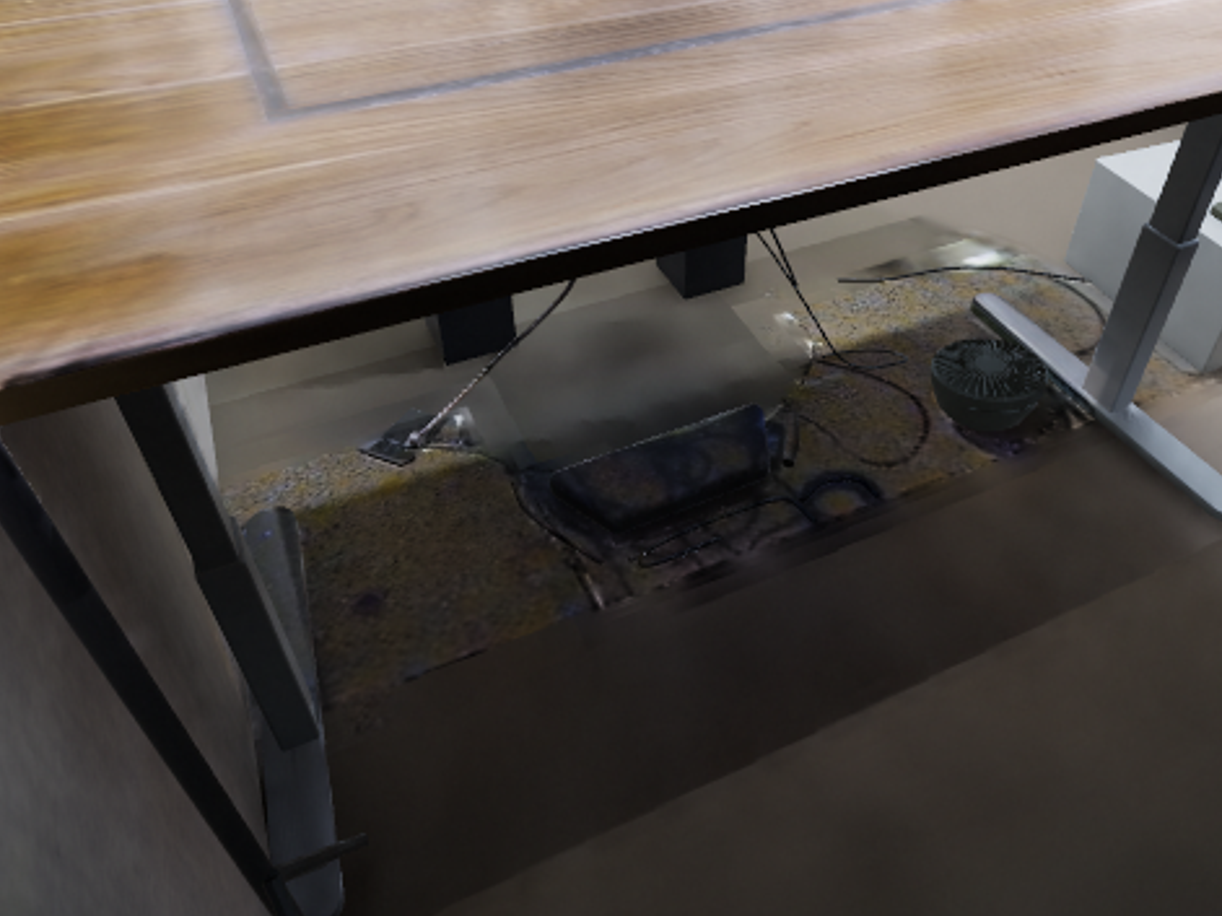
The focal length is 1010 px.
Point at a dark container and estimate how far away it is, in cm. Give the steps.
Location: (722, 450)
Endpoints: (570, 508), (767, 440)
Size in pixels = sqrt((767 - 570)**2 + (508 - 440)**2) = 208 px
Real size ~ 35.0 cm
Distance = focal length * real size / size in pixels = 1010 * 35.0 / 208 = 170.0 cm
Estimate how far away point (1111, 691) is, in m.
1.432
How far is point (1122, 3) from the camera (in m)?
1.023
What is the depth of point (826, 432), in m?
1.806
